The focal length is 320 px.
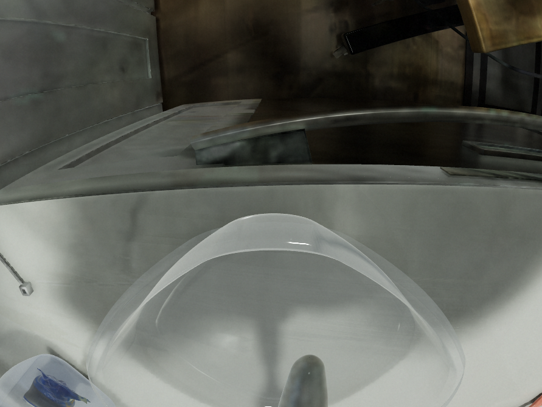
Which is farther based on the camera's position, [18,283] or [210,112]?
[210,112]

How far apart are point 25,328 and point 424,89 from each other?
1148 mm

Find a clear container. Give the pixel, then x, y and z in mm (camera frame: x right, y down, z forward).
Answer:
(227, 293), at (-22, 45, 158)

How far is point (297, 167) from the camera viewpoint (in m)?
0.159

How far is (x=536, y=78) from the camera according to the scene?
2.943 feet

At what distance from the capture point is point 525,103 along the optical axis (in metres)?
0.940

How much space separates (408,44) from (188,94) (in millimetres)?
730

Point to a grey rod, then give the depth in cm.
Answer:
(25, 291), 16.0 cm

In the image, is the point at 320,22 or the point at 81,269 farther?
the point at 320,22

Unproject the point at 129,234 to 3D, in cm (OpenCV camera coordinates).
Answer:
(-6.9, 1.4, 14.8)

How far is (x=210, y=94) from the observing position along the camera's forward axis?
988 millimetres

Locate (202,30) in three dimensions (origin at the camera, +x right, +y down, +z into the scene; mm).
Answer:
(-214, -546, 908)

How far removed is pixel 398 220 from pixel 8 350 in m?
0.311

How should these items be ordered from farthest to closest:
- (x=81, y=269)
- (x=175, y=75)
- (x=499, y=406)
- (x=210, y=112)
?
(x=175, y=75) → (x=210, y=112) → (x=499, y=406) → (x=81, y=269)

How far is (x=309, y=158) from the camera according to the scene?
232 mm

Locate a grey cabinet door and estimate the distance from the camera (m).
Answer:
(3,98), 0.291 m

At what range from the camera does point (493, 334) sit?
0.175 metres

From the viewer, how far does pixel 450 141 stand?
32.8 centimetres

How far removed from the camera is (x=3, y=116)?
288mm

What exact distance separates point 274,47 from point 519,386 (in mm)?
998
